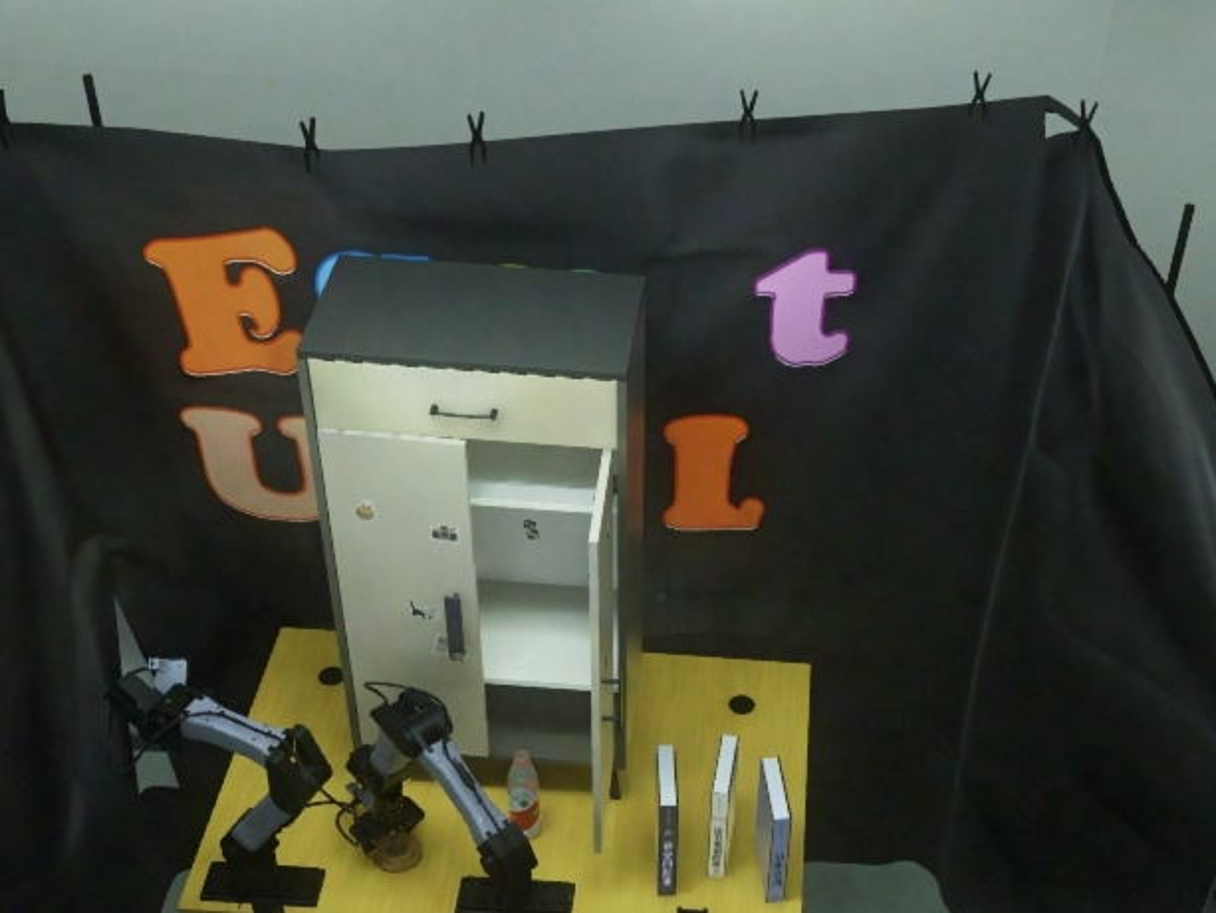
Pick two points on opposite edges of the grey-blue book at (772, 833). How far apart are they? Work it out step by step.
True size ≈ 29.5 cm
Edge pixels: (767, 902), (778, 756)
Size in the image = sqrt((778 - 767)^2 + (902 - 756)^2) = 146 px
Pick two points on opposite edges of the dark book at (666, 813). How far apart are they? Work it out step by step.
True size ≈ 30.5 cm
Edge pixels: (666, 746), (666, 894)
Size in the image = 894 - 746 = 148 px
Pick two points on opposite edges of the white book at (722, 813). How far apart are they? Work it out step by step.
True size ≈ 29.1 cm
Edge pixels: (718, 876), (727, 736)
Size in the image = sqrt((727 - 718)^2 + (876 - 736)^2) = 140 px
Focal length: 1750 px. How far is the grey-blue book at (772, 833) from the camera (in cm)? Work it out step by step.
Depth = focal length * true size / size in the image = 1750 * 29.5 / 146 = 353.6 cm
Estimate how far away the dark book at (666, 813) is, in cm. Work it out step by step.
Depth = focal length * true size / size in the image = 1750 * 30.5 / 148 = 360.6 cm
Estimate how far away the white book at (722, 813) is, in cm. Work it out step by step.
Depth = focal length * true size / size in the image = 1750 * 29.1 / 140 = 363.8 cm
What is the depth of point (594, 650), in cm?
302.0
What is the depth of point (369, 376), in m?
2.968
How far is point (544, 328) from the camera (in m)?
3.026
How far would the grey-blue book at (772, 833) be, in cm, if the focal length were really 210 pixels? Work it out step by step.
Depth = focal length * true size / size in the image = 210 * 29.5 / 146 = 42.4 cm
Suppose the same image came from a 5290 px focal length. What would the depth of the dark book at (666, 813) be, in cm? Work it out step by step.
Depth = focal length * true size / size in the image = 5290 * 30.5 / 148 = 1090.2 cm
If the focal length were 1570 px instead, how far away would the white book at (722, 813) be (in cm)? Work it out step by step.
Depth = focal length * true size / size in the image = 1570 * 29.1 / 140 = 326.3 cm
